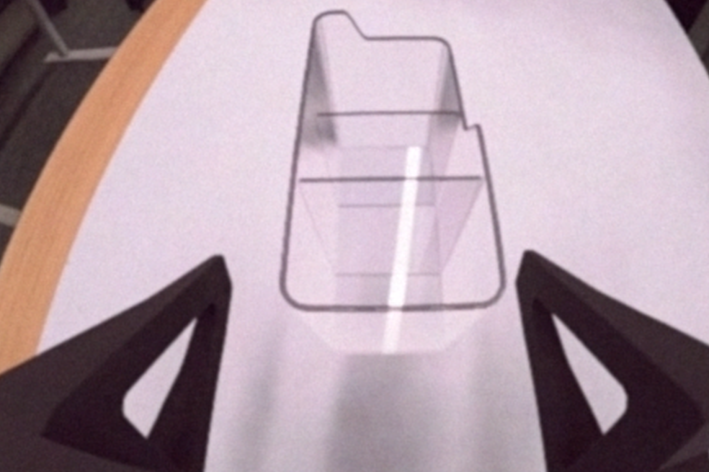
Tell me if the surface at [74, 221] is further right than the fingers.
no
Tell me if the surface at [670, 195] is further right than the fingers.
yes
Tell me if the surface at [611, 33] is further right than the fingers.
yes
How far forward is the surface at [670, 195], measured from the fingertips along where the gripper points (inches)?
4.0 in
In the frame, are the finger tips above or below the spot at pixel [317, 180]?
below
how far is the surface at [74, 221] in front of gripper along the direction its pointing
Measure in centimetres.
11.5 cm
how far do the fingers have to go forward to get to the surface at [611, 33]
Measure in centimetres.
25.3 cm
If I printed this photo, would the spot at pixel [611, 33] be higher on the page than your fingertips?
yes
